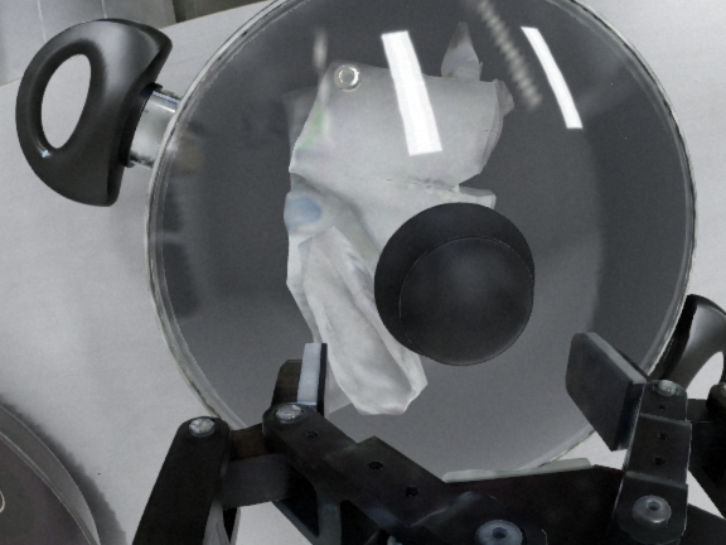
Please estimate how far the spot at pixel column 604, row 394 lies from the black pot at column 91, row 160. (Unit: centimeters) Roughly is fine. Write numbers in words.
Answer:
twenty-one centimetres
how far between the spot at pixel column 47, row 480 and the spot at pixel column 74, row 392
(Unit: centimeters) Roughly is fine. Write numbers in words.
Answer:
seven centimetres
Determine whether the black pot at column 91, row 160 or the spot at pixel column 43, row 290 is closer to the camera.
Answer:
the black pot at column 91, row 160
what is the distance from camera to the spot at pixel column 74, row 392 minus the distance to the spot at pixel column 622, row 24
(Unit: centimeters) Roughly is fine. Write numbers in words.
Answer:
six centimetres
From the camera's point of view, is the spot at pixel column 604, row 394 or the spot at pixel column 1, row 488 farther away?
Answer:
the spot at pixel column 1, row 488
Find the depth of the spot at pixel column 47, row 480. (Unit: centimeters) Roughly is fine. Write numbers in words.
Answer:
thirty centimetres
